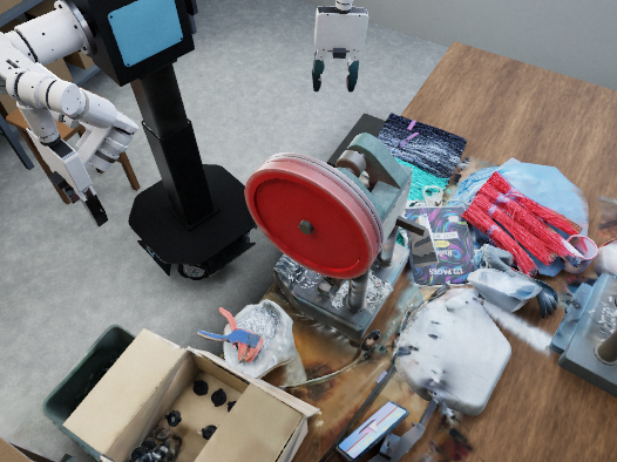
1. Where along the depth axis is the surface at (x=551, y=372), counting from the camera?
4.2 ft
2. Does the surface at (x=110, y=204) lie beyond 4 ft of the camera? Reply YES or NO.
YES
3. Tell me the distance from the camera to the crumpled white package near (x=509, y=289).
4.4 ft
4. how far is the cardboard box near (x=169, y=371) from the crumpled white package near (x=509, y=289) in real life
2.8 ft
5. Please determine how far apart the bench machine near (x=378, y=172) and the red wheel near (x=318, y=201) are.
0.8 ft
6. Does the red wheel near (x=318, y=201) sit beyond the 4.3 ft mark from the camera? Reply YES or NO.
NO
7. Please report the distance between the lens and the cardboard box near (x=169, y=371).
3.8 ft
